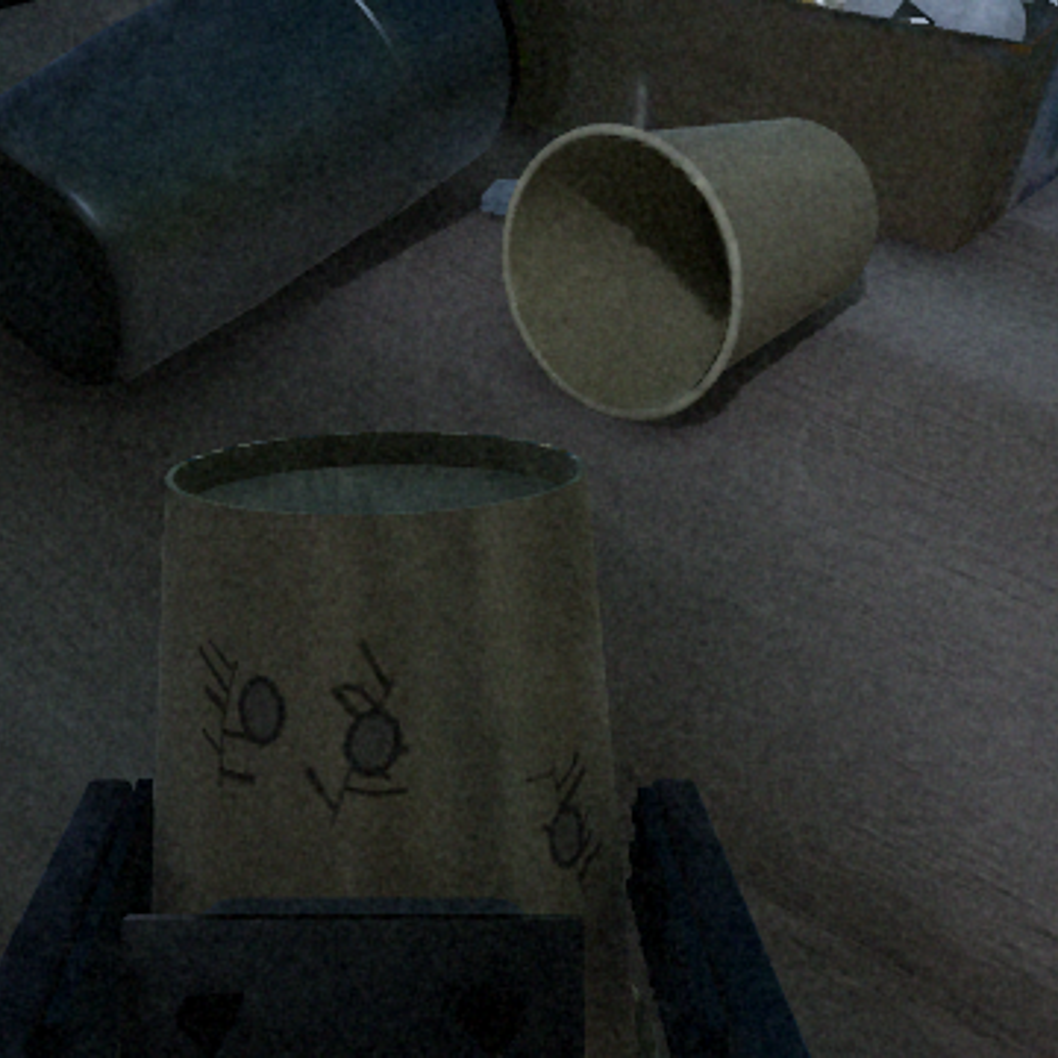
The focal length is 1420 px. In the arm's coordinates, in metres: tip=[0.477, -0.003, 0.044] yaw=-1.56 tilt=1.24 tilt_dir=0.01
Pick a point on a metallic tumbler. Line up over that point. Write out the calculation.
Metallic tumbler: pixel (113, 254)
Spot straight below the gripper: (394, 1019)
Offset right in the image ≈ -0.068 m
Offset up in the image ≈ 0.172 m
Image right, in the arm's axes = (cos(yaw), sin(yaw)) = (cos(-1.56), sin(-1.56)) = (0.011, -1.000)
Image up, in the arm's axes = (-sin(yaw), cos(yaw)) = (1.000, 0.011)
Move = offset right × image right + offset up × image up = -0.068 × (0.011, -1.000) + 0.172 × (1.000, 0.011) = (0.171, 0.070) m
New position = tip + move = (0.477, -0.003) + (0.171, 0.070) = (0.648, 0.067) m
Length of the move = √(0.171² + 0.070²) = 0.185 m
Lined up before moving (within 0.02 m)? 0.185 ≥ 0.02, so no
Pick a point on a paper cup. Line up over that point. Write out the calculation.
Paper cup: pixel (621, 227)
Spot straight below the gripper: (394, 1019)
Offset right in the image ≈ 0.061 m
Offset up in the image ≈ 0.231 m
Image right, in the arm's axes = (cos(yaw), sin(yaw)) = (cos(-1.56), sin(-1.56)) = (0.011, -1.000)
Image up, in the arm's axes = (-sin(yaw), cos(yaw)) = (1.000, 0.011)
Move = offset right × image right + offset up × image up = 0.061 × (0.011, -1.000) + 0.231 × (1.000, 0.011) = (0.232, -0.058) m
New position = tip + move = (0.477, -0.003) + (0.232, -0.058) = (0.709, -0.061) m
Length of the move = √(0.232² + (-0.058)²) = 0.239 m
Lined up before moving (within 0.02 m)? 0.239 ≥ 0.02, so no
